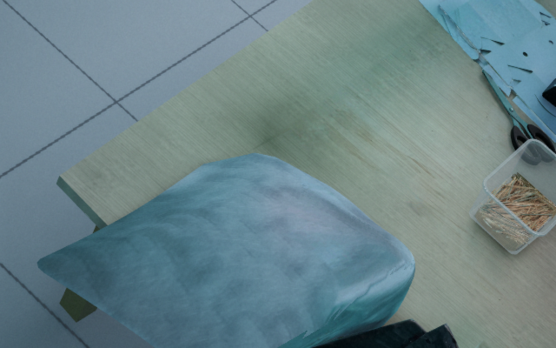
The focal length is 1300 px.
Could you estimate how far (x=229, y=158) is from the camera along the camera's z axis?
1816 millimetres

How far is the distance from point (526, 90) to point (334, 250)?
2.284 feet

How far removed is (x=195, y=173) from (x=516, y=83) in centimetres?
68.2

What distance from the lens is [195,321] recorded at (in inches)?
63.30

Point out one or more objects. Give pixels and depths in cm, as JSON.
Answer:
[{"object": "clear plastic container", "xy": [542, 171], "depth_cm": 204.8}, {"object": "sack", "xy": [214, 230], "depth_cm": 163.1}, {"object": "black handled scissors", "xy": [517, 131], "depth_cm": 212.8}]

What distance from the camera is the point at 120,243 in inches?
63.53

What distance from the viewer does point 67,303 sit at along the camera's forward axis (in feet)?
6.38

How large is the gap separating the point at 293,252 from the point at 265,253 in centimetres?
3.7

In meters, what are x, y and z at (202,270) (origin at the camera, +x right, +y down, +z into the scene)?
(-0.093, 0.118, 1.607)

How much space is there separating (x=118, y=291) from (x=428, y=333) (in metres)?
0.42

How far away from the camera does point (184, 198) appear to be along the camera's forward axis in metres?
1.72

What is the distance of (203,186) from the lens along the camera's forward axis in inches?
68.73

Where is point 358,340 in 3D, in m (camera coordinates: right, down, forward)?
(0.105, 0.217, 1.700)

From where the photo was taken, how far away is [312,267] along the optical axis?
1.64m

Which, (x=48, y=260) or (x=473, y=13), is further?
(x=473, y=13)

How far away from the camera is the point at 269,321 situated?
160.6 cm

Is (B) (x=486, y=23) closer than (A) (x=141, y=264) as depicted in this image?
No

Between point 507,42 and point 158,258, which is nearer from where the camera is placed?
point 158,258
